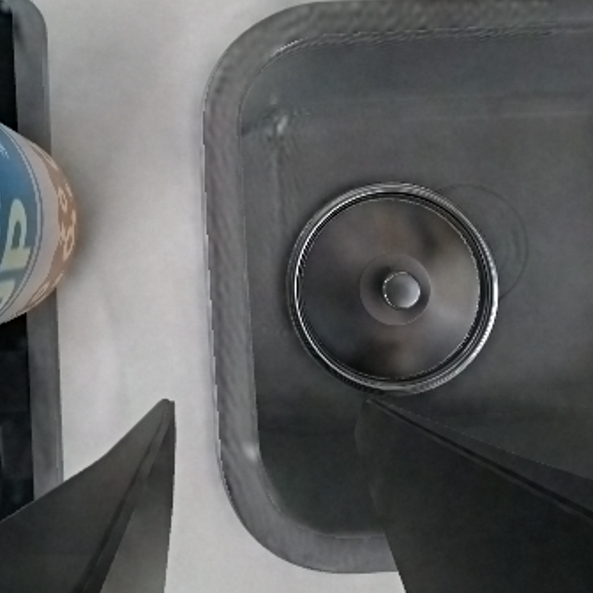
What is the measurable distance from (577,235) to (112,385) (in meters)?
0.219

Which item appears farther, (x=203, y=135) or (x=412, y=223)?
(x=412, y=223)

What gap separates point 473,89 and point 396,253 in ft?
0.256

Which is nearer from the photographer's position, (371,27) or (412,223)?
(371,27)

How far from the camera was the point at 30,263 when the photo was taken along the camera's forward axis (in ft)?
0.338

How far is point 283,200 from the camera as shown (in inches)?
8.74

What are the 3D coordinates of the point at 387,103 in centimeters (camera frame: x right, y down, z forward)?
(3.9, -8.9, 22.0)

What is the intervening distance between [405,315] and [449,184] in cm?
6.4

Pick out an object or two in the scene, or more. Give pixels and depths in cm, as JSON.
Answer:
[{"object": "lid", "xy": [413, 325], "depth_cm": 23.7}]

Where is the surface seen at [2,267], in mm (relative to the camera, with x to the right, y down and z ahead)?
(-58, -6, 87)

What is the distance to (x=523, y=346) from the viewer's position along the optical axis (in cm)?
25.4

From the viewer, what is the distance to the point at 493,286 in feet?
0.798

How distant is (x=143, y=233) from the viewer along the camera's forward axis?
14.9 cm

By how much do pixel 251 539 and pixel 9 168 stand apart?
13.6cm

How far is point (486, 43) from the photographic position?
17.1 cm

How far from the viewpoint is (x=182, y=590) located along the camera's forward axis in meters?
0.166

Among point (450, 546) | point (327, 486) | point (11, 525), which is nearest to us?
point (11, 525)

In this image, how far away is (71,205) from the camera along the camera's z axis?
13.3 centimetres
